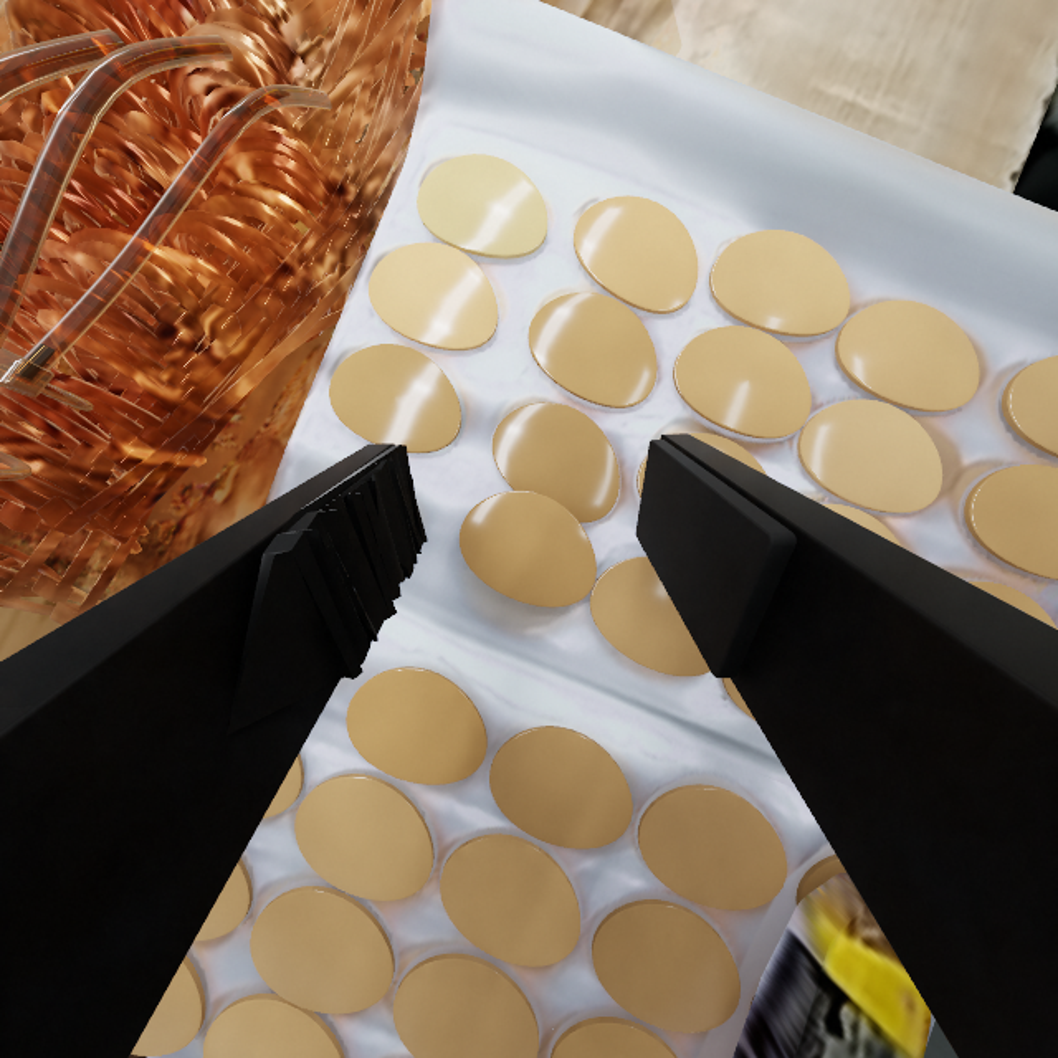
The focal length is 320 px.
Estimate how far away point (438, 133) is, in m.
0.122
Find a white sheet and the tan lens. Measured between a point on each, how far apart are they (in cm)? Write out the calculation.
White sheet: at (523, 675), depth ≈ 11.7 cm
Tan lens: at (556, 569), depth ≈ 10.9 cm
Difference across the image ≈ 4.1 cm
Depth difference = 11.7 − 10.9 = 0.8 cm
Distance = √(difference across the image² + depth difference²) = √(4.1² + 0.8²) = 4.2 cm
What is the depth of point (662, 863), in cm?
10.6
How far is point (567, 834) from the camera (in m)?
0.107
